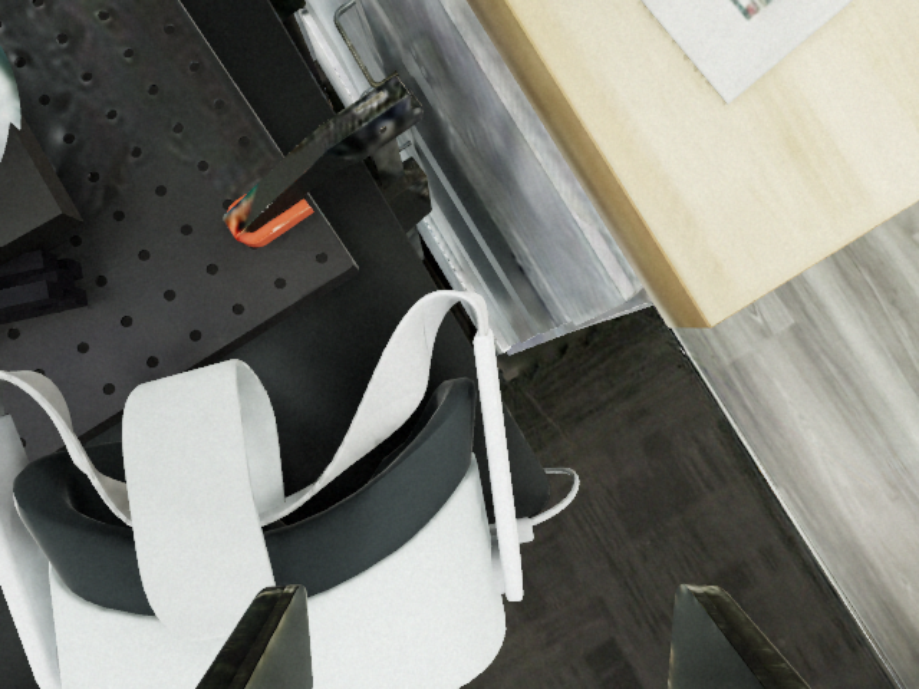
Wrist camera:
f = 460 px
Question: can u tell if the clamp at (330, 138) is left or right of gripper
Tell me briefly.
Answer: Left!

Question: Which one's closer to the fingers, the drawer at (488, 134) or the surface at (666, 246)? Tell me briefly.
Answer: Go with the surface at (666, 246).

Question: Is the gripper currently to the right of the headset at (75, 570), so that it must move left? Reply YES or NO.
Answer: YES.

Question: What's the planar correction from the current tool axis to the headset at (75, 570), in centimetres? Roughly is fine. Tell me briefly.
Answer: Shift 13 centimeters to the left and 4 centimeters down.

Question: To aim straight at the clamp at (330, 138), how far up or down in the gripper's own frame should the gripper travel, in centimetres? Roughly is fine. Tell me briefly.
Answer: Jog 12 centimeters up.

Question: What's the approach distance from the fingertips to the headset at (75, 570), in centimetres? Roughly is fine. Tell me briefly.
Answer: That'd be 8 centimeters.

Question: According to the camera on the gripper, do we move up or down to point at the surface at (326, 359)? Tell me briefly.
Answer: Camera frame says up.

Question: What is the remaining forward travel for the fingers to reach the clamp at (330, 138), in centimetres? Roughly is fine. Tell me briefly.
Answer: Approx. 15 centimeters.

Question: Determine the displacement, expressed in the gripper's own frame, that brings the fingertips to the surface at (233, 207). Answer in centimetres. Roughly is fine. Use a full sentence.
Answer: The gripper should go 12 centimeters to the left, 9 centimeters up and 16 centimeters forward.

